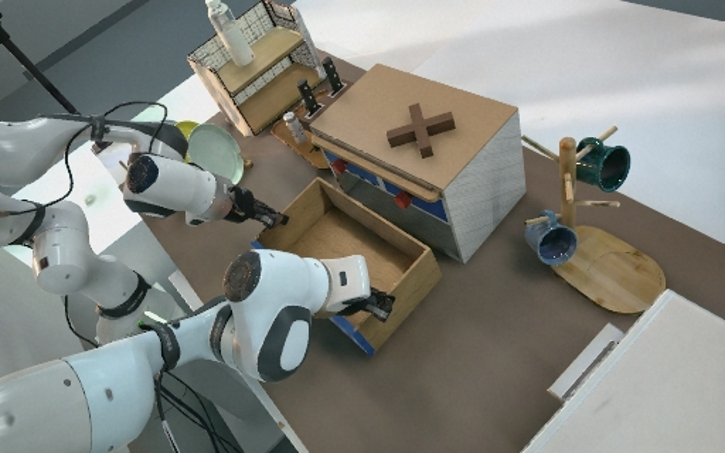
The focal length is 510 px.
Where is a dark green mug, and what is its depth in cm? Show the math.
Pixel: (595, 166)
Edges: (594, 186), (606, 146)
Apparent size = √((606 − 594)² + (186 − 146)²) = 42 px
True size ≈ 6.7 cm
Distance = focal length × true size / apparent size = 510 × 6.7 / 42 = 81.4 cm
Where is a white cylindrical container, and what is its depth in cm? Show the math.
Pixel: (244, 53)
Edges: (215, 6), (247, 63)
Apparent size = √((247 − 215)² + (63 − 6)²) = 65 px
True size ≈ 17.5 cm
Distance = focal length × true size / apparent size = 510 × 17.5 / 65 = 137.3 cm
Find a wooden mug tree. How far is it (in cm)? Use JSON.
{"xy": [618, 289], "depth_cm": 92.3}
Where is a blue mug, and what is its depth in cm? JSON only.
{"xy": [540, 235], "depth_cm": 92.1}
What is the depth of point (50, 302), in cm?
236.4
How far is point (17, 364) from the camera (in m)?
1.687
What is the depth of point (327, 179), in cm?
135.0
